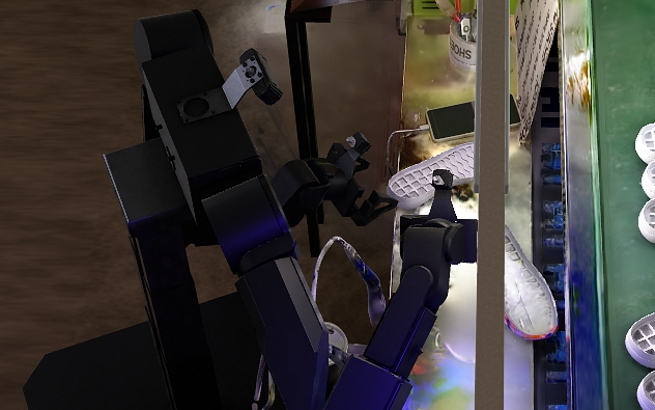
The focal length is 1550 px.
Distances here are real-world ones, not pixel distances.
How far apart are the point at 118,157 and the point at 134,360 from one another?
2.550ft

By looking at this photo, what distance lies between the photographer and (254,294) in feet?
7.288

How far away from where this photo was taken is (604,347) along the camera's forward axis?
2.101 meters

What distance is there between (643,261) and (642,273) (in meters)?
0.023

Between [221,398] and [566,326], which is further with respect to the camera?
[221,398]

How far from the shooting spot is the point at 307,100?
131.53 inches

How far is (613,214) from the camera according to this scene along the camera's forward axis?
2.258 m

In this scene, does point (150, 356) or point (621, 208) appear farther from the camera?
point (150, 356)

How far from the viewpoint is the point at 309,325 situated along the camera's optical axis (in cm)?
220.2

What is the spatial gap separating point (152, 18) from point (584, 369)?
0.920 m

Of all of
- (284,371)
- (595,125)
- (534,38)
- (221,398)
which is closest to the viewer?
(284,371)

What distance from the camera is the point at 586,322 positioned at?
6.984ft

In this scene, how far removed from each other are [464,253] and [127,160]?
56.6 cm

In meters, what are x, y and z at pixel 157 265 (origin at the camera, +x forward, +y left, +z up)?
(2.495, 0.274, -0.097)

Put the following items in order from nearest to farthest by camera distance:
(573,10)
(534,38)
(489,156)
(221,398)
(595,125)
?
(489,156) < (595,125) < (573,10) < (534,38) < (221,398)

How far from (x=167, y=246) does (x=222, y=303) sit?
29.91 inches

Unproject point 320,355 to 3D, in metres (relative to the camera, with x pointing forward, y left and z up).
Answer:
(2.210, 0.010, -0.215)

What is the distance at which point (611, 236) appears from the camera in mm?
2232

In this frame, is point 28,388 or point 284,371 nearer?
point 284,371

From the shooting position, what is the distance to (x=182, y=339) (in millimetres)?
2659

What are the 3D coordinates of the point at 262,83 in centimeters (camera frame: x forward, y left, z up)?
(233.0, 9.7, 18.3)

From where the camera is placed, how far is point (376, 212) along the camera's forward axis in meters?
2.636

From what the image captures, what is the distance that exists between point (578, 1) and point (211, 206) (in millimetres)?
732
